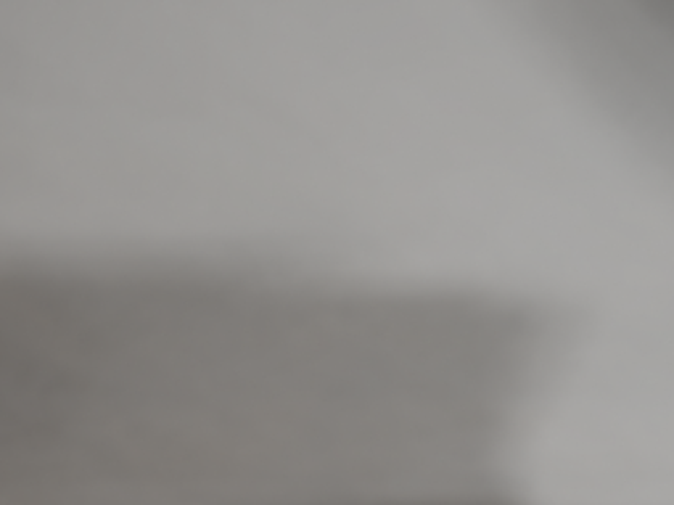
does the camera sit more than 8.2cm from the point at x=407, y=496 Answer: yes
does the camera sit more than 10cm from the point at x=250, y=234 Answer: no
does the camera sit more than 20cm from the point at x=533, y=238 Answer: no
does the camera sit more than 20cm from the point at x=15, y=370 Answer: no
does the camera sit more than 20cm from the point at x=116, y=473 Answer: no
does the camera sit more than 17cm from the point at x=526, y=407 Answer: no
